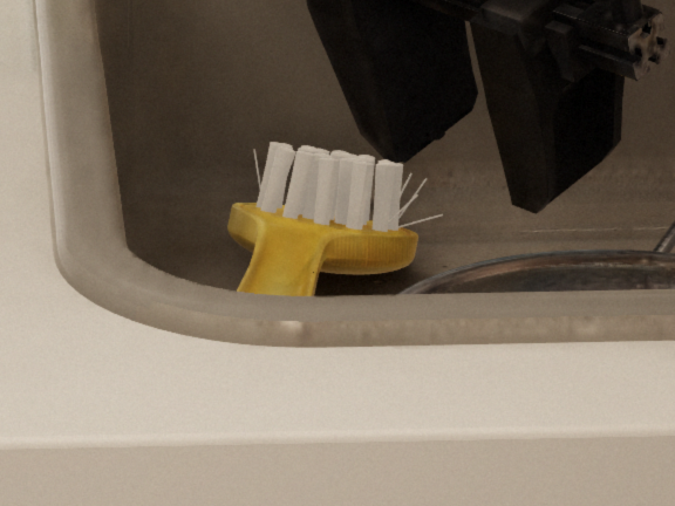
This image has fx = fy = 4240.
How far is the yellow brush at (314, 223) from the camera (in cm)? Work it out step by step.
Real span ~ 4.1 cm
Opposite edges: (230, 214), (418, 234)
Span in the image = sqrt((418 - 230)**2 + (234 - 214)**2) = 189 px
Distance = focal length * real span / span in the image = 4240 * 4.1 / 189 = 92.0 cm
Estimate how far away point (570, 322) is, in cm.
71.8
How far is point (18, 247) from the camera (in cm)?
75.9
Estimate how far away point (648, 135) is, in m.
0.955
